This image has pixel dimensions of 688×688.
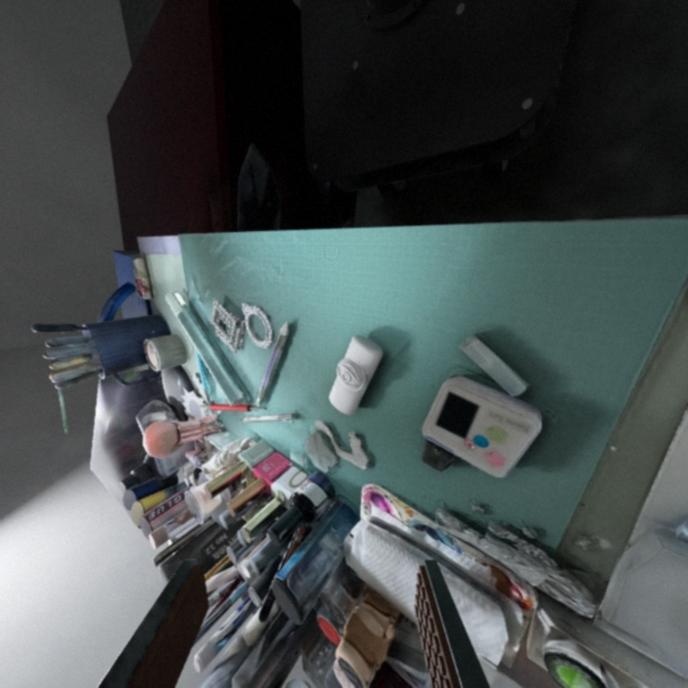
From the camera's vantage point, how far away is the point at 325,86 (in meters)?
0.538

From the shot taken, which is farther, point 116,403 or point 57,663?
point 116,403

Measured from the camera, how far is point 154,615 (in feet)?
0.236

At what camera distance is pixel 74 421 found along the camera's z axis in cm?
79.9

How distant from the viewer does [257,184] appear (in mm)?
447

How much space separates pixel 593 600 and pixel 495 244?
20.6cm

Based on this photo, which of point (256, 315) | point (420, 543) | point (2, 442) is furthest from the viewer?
point (2, 442)

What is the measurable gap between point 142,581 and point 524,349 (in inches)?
24.80

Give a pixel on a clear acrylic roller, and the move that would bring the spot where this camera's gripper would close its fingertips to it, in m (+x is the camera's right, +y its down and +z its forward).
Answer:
(191,324), offset (-0.197, -0.112, 0.238)

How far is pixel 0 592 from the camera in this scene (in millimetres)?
383

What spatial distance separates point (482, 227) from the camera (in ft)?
0.433

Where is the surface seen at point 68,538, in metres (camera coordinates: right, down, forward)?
(-0.516, 0.363, 0.460)

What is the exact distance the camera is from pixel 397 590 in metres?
0.194

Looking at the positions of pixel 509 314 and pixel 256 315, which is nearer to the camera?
pixel 509 314

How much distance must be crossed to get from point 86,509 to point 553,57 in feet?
3.698

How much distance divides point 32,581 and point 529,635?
0.695m

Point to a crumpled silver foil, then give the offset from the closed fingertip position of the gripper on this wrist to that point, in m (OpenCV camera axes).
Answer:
(545,568), offset (0.132, 0.049, 0.046)

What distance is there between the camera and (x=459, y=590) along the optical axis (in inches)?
6.41

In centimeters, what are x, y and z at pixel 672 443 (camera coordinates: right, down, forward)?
(14.7, 4.5, 11.0)
